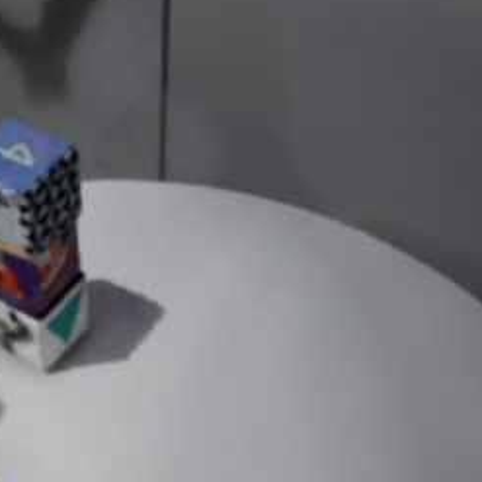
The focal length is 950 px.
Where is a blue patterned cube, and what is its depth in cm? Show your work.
Position in the image: (36, 186)
Edges: (17, 122), (17, 251)
Apparent size = 251 - 122 = 129 px
Real size: about 11.3 cm
Depth = focal length * real size / apparent size = 950 * 11.3 / 129 = 83.2 cm
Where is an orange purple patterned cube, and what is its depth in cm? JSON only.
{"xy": [8, 274], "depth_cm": 85.9}
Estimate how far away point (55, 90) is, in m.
1.875
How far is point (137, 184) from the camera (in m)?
1.155
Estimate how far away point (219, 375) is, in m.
0.958
